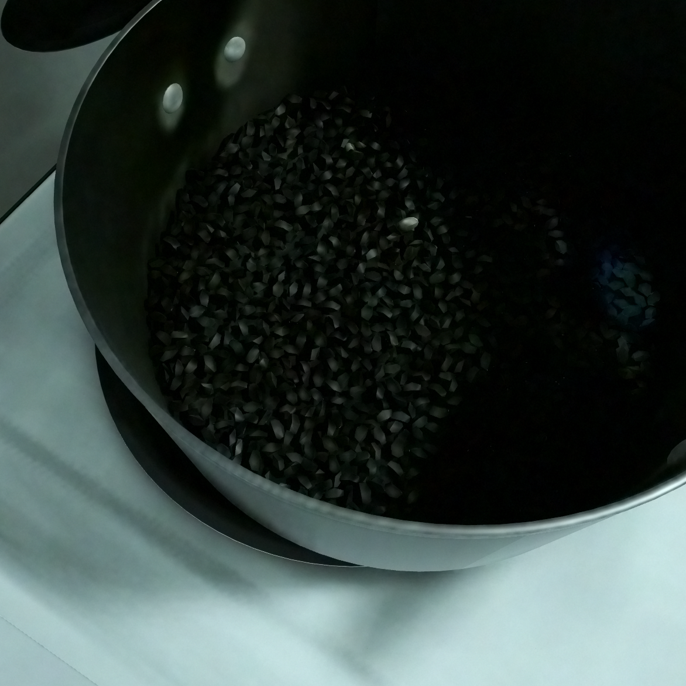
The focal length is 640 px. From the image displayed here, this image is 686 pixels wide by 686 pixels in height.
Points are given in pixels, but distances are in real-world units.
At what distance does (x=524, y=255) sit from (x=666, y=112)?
0.076 metres

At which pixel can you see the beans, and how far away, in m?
(380,353), 0.272 m

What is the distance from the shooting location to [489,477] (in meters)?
0.250

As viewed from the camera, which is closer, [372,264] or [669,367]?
[669,367]

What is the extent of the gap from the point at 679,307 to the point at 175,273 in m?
0.205

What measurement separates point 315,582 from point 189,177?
179mm

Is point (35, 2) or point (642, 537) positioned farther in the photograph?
point (642, 537)

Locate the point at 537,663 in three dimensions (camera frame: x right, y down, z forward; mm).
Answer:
(72, 119, 237)

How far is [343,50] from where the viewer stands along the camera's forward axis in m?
0.284

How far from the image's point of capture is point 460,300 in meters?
0.276

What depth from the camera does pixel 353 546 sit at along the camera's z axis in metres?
0.182

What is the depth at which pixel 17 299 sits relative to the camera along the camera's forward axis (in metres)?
0.300

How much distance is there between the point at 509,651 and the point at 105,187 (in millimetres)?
222

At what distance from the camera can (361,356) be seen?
271 mm

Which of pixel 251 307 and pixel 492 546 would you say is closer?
pixel 492 546

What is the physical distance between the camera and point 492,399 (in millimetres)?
263

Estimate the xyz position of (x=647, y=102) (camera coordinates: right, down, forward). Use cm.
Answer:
(12.0, -9.5, 25.1)

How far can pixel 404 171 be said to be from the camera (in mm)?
294
